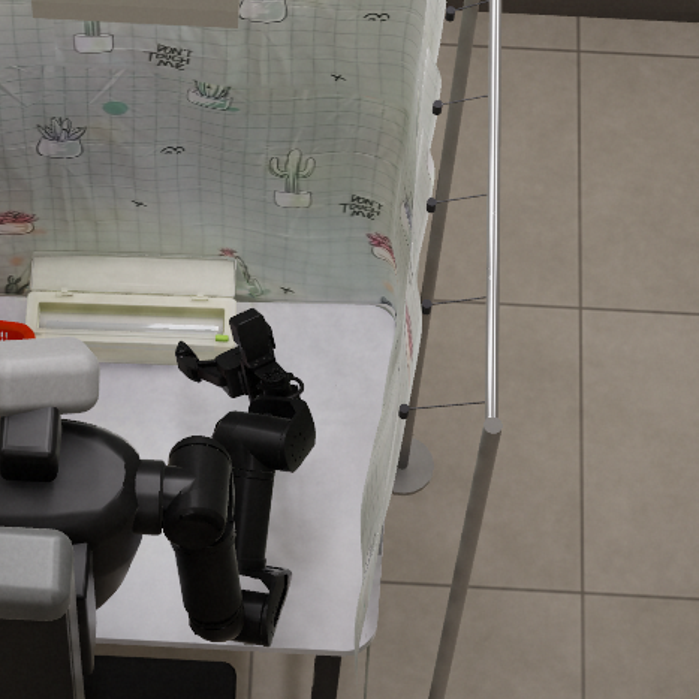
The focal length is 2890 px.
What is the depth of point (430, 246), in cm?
469.7
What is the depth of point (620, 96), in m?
5.83
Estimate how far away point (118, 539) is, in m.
3.93
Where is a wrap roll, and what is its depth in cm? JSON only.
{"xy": [42, 315], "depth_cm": 465.1}
